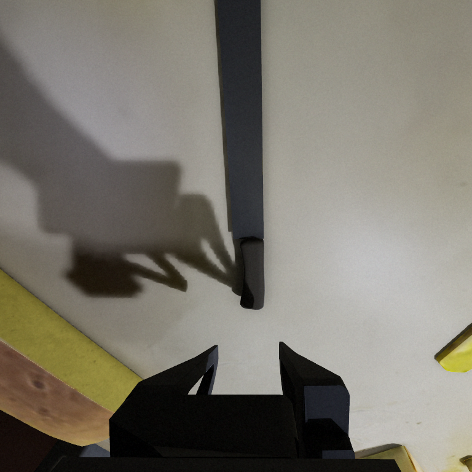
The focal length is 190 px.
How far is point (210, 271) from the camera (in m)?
0.19
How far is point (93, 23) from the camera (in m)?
0.13
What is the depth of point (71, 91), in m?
0.14
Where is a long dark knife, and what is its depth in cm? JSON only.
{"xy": [241, 172], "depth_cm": 15.1}
